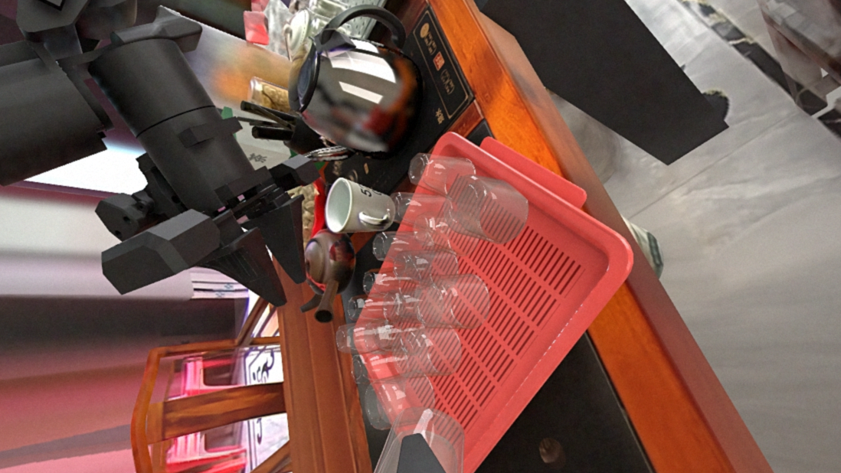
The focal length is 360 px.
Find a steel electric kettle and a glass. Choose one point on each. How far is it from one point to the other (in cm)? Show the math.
Steel electric kettle: pixel (383, 96), depth ≈ 46.3 cm
Glass: pixel (464, 296), depth ≈ 32.7 cm
Difference in the image plane ≈ 25.3 cm
Depth difference = 46.3 - 32.7 = 13.6 cm
Distance = sqrt(difference in the image plane^2 + depth difference^2) = sqrt(25.3^2 + 13.6^2) = 28.7 cm
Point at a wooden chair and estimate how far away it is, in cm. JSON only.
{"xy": [181, 417], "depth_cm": 132.0}
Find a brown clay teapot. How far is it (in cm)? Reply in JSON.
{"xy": [340, 246], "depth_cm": 58.8}
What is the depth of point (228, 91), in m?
0.70
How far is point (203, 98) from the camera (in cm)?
25.6
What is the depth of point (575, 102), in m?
0.63
